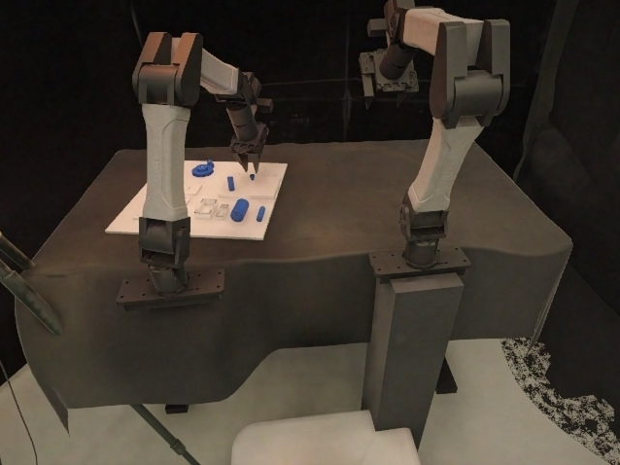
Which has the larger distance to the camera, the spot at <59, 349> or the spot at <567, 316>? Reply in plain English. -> Between the spot at <59, 349> and the spot at <567, 316>, the one lying at greater depth is the spot at <567, 316>.
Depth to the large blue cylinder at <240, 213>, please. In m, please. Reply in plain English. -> The range from the camera to the large blue cylinder at <240, 213> is 0.959 metres.
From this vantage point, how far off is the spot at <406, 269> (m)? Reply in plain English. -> From where the picture was taken, the spot at <406, 269> is about 0.806 metres away.
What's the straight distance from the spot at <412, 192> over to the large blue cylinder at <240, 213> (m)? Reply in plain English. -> The straight-line distance between the spot at <412, 192> and the large blue cylinder at <240, 213> is 0.416 metres.
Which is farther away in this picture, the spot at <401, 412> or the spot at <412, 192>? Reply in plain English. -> Of the two, the spot at <401, 412> and the spot at <412, 192>, the farther is the spot at <401, 412>.
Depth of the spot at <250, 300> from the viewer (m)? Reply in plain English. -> From the lens, the spot at <250, 300> is about 0.899 metres away.
